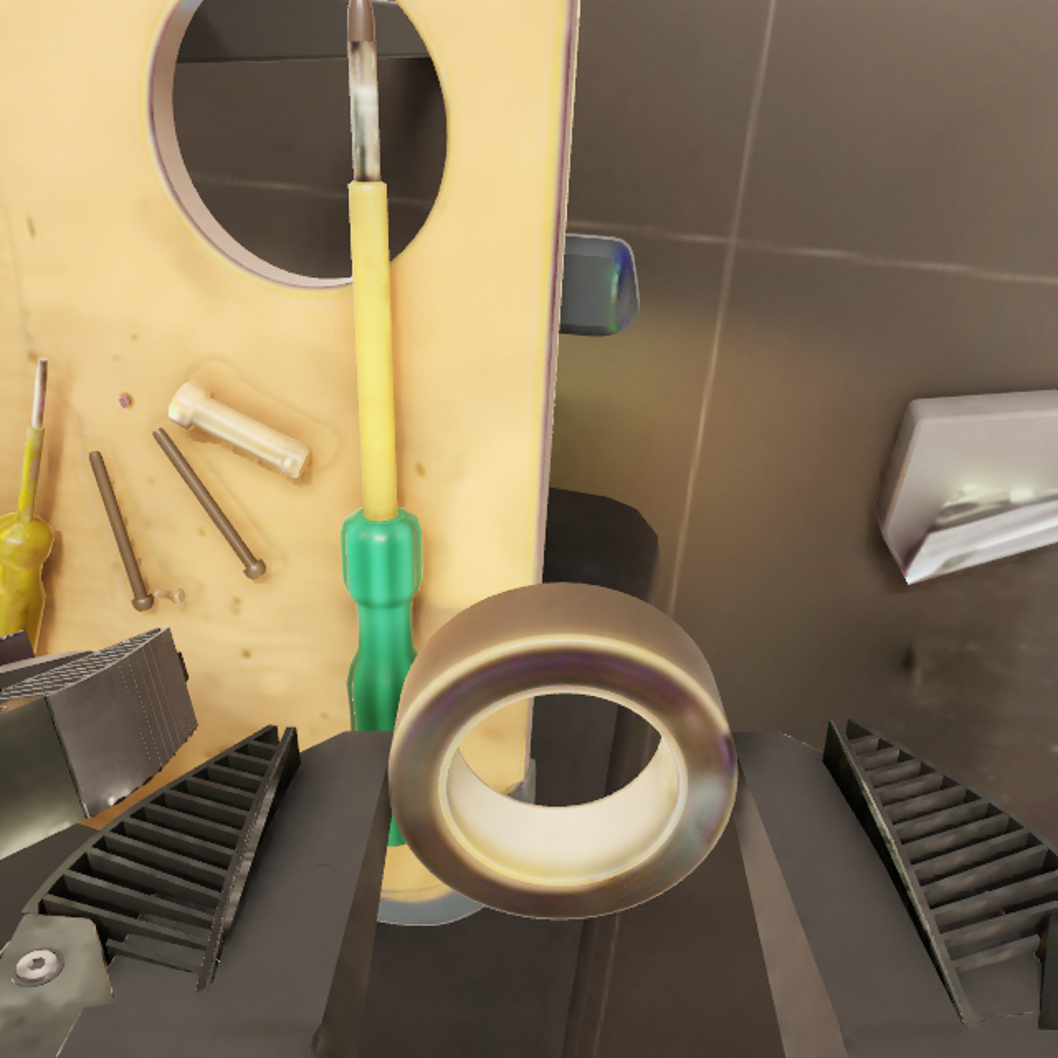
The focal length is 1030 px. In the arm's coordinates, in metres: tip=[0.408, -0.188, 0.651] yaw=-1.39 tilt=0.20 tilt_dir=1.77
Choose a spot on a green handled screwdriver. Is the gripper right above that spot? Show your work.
Green handled screwdriver: at (372, 676)
Going straight down, the gripper lands at: (706, 213)
Gap right in the picture: about -0.072 m
Gap up in the picture: about -0.061 m
Picture right, in the arm's axes = (cos(yaw), sin(yaw)) = (cos(-1.39), sin(-1.39)) = (0.180, -0.984)
Picture up, in the arm's axes = (-sin(yaw), cos(yaw)) = (0.984, 0.180)
Move = gap right * picture right + gap up * picture up = -0.072 * (0.180, -0.984) + (-0.061) * (0.984, 0.180) = (-0.073, 0.060) m
Goal = tip + move = (0.408, -0.188) + (-0.073, 0.060) = (0.335, -0.128) m
Distance to move = sqrt((-0.073)^2 + 0.060^2) = 0.094 m
Lined up (within 0.02 m)? 0.094 >= 0.02, so no
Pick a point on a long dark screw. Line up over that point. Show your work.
Long dark screw: at (179, 460)
Going straight down, the gripper lands at: (706, 213)
Gap right in the picture: about -0.135 m
Gap up in the picture: about -0.004 m
Picture right, in the arm's axes = (cos(yaw), sin(yaw)) = (cos(-1.39), sin(-1.39)) = (0.180, -0.984)
Picture up, in the arm's axes = (-sin(yaw), cos(yaw)) = (0.984, 0.180)
Move = gap right * picture right + gap up * picture up = -0.135 * (0.180, -0.984) + (-0.004) * (0.984, 0.180) = (-0.028, 0.132) m
Goal = tip + move = (0.408, -0.188) + (-0.028, 0.132) = (0.380, -0.056) m
Distance to move = sqrt((-0.028)^2 + 0.132^2) = 0.135 m
Lined up before the move (within 0.02 m)? 0.135 >= 0.02, so no
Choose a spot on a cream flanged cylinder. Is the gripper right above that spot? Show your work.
Cream flanged cylinder: at (240, 433)
Going straight down, the gripper lands at: (706, 213)
Gap right in the picture: about -0.110 m
Gap up in the picture: about 0.009 m (measured parallel to the ground, though from here the point appears below the landing spot)
Picture right, in the arm's axes = (cos(yaw), sin(yaw)) = (cos(-1.39), sin(-1.39)) = (0.180, -0.984)
Picture up, in the arm's axes = (-sin(yaw), cos(yaw)) = (0.984, 0.180)
Move = gap right * picture right + gap up * picture up = -0.110 * (0.180, -0.984) + 0.009 * (0.984, 0.180) = (-0.011, 0.110) m
Goal = tip + move = (0.408, -0.188) + (-0.011, 0.110) = (0.397, -0.078) m
Distance to move = sqrt((-0.011)^2 + 0.110^2) = 0.111 m
Lined up (within 0.02 m)? 0.111 >= 0.02, so no
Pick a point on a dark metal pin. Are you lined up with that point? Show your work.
Dark metal pin: at (101, 476)
Going straight down, the gripper lands at: (706, 213)
Gap right in the picture: about -0.162 m
Gap up in the picture: about -0.011 m
Picture right, in the arm's axes = (cos(yaw), sin(yaw)) = (cos(-1.39), sin(-1.39)) = (0.180, -0.984)
Picture up, in the arm's axes = (-sin(yaw), cos(yaw)) = (0.984, 0.180)
Move = gap right * picture right + gap up * picture up = -0.162 * (0.180, -0.984) + (-0.011) * (0.984, 0.180) = (-0.040, 0.157) m
Goal = tip + move = (0.408, -0.188) + (-0.040, 0.157) = (0.368, -0.031) m
Distance to move = sqrt((-0.040)^2 + 0.157^2) = 0.162 m
Lined up (within 0.02 m)? 0.162 >= 0.02, so no
